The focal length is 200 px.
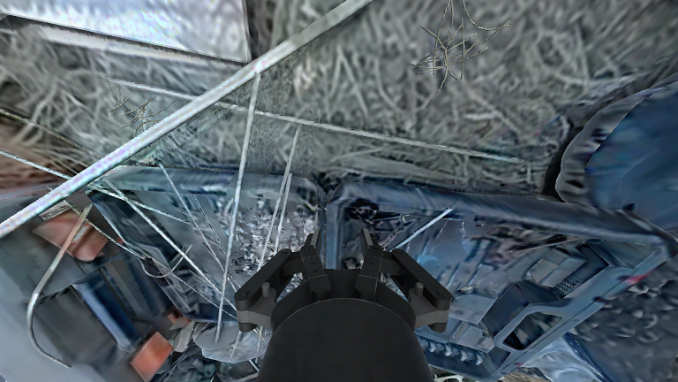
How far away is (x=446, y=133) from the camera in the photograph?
21.1 cm

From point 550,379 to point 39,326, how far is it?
0.740 meters

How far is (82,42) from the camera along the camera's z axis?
0.674 ft

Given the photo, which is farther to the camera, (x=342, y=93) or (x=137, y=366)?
(x=137, y=366)

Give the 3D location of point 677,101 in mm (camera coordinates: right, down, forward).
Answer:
(235, -62, 137)

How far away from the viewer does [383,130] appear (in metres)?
0.215

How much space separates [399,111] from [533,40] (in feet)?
0.379

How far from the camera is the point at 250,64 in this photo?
161 mm

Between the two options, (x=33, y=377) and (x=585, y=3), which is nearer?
(x=585, y=3)

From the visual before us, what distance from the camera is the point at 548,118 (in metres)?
0.200

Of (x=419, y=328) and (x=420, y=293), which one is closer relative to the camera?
(x=420, y=293)

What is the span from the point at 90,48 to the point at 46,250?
0.743 ft

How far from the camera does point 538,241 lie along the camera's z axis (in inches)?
8.22

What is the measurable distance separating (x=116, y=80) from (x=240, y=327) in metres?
0.295

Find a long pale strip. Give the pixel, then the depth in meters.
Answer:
[109,164], 0.174 meters

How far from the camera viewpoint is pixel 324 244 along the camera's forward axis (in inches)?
12.83

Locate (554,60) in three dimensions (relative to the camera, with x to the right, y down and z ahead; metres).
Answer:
(0.189, -0.114, 0.172)

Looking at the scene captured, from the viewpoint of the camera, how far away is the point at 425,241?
9.63 inches
